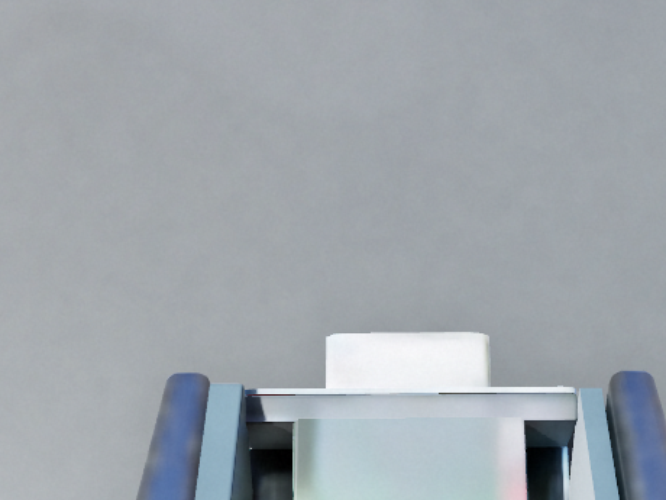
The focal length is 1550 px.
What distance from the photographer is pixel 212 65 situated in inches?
8.36

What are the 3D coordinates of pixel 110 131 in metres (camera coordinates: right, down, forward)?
(-0.030, -0.016, 0.209)

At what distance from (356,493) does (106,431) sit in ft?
0.21

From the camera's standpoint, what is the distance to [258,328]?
0.655 ft

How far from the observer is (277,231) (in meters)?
0.20

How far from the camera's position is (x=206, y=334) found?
200mm

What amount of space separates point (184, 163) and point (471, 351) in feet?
0.24

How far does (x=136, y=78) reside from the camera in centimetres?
21.2

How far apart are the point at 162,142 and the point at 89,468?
4.5cm

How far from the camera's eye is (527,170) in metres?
0.21

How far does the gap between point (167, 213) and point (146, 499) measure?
8.2 centimetres

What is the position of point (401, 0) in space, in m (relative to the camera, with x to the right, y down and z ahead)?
(0.010, -0.034, 0.215)

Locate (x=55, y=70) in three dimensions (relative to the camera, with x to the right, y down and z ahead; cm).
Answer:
(-3.8, -2.4, 21.3)

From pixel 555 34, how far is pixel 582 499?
9.3 cm

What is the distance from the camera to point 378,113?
0.687 feet

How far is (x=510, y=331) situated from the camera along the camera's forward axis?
19.9cm

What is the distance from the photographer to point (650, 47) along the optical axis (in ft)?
0.69
